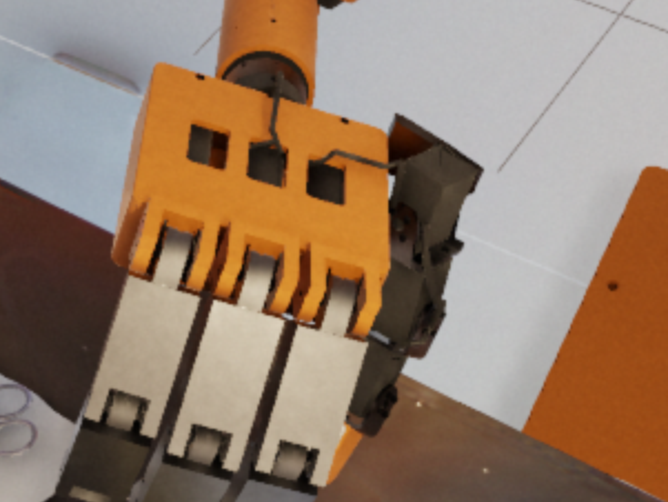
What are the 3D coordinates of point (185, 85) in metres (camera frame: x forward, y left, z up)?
(0.955, 0.070, 0.077)

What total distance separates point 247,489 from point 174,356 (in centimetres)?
7.1

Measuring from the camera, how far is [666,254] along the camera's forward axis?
1943 mm

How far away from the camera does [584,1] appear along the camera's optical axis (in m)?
2.656

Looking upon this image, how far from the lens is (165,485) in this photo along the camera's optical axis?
87.5cm

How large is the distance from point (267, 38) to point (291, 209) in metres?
0.138

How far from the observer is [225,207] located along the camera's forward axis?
2.891ft

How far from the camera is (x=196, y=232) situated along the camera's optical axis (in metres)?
0.860

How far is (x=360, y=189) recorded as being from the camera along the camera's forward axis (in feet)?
3.056

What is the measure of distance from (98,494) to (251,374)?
0.365 ft

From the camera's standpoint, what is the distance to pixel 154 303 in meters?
0.842

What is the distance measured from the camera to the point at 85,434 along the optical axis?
859 millimetres

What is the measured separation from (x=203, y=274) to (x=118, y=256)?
0.053m

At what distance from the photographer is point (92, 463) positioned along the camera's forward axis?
0.877 meters

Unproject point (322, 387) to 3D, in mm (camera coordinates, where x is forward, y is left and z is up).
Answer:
(856, 5, -58)

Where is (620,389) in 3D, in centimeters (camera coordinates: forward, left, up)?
(183.4, -25.8, -12.5)

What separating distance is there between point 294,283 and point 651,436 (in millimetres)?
1008
